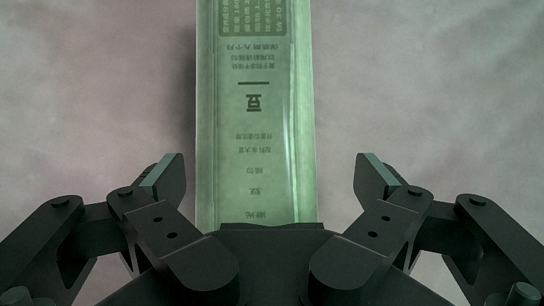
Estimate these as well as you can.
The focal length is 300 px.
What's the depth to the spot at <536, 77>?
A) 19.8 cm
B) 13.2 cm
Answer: A)
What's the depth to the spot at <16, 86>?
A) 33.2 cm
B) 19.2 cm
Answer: B)
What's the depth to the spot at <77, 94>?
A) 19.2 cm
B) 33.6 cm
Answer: A)
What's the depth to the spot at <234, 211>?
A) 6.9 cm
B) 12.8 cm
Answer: B)
